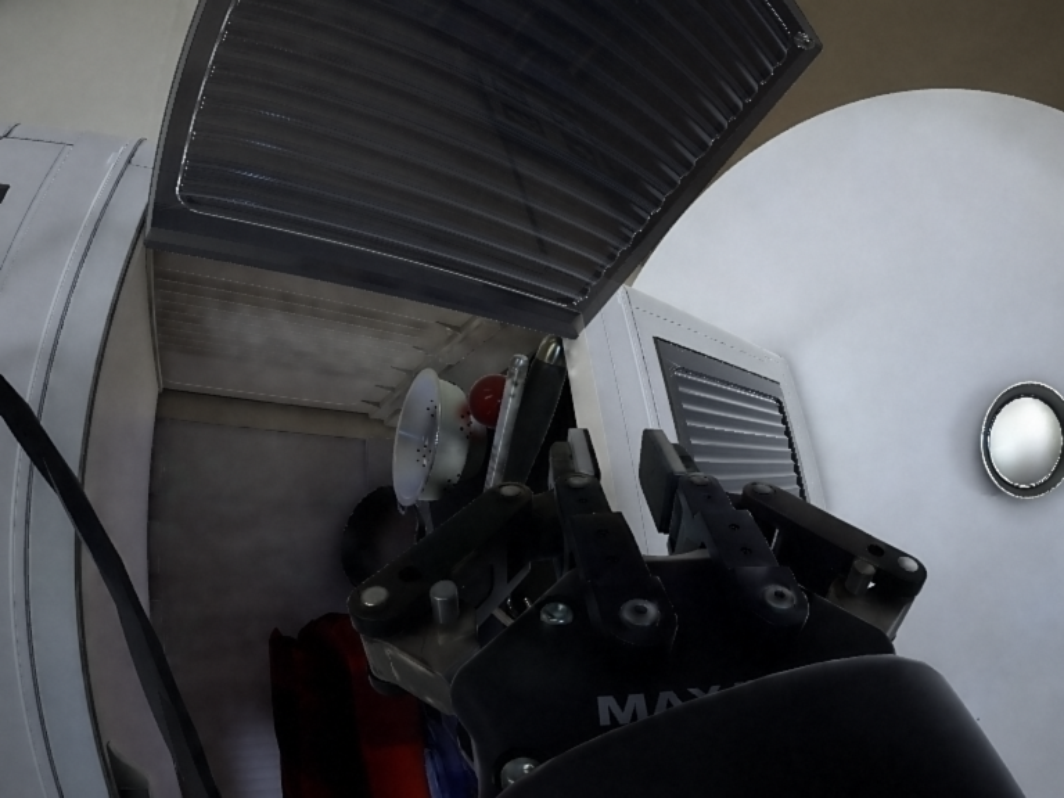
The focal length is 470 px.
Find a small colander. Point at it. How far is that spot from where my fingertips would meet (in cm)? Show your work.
Where the fingertips would meet: pixel (610, 456), depth ≈ 17.1 cm
Small colander: pixel (441, 445), depth ≈ 29.8 cm
Ahead = object depth - fingertip depth = 29.8 - 17.1 = 12.7 cm
Right of the fingertips ≈ -8.7 cm
Down from the fingertips ≈ 0.9 cm
Distance = sqrt(ahead^2 + right^2 + down^2) = sqrt(12.7^2 + (-8.7)^2 + 0.9^2) = 15.4 cm
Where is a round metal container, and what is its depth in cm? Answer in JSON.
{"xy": [1023, 471], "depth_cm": 23.8}
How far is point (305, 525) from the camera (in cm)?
36.8
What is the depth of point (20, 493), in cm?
6.9
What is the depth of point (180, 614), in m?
0.271
